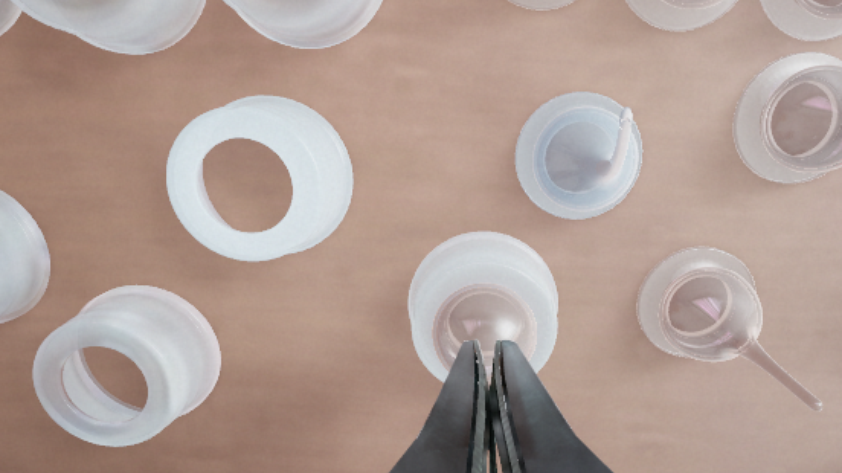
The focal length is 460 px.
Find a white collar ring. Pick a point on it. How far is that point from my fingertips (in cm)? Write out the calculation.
Where the fingertips would meet: at (485, 367), depth ~ 9.6 cm
White collar ring: at (325, 156), depth ~ 11.7 cm
Ahead = object depth - fingertip depth = 11.7 - 9.6 = 2.1 cm
Right of the fingertips ~ -4.0 cm
Down from the fingertips ~ -4.7 cm
Total distance = sqrt(ahead**2 + right**2 + down**2) = sqrt(2.1**2 + (-4.0)**2 + (-4.7)**2) = 6.5 cm
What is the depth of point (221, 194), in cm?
13.2
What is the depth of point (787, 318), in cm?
14.0
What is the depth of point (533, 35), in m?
0.12
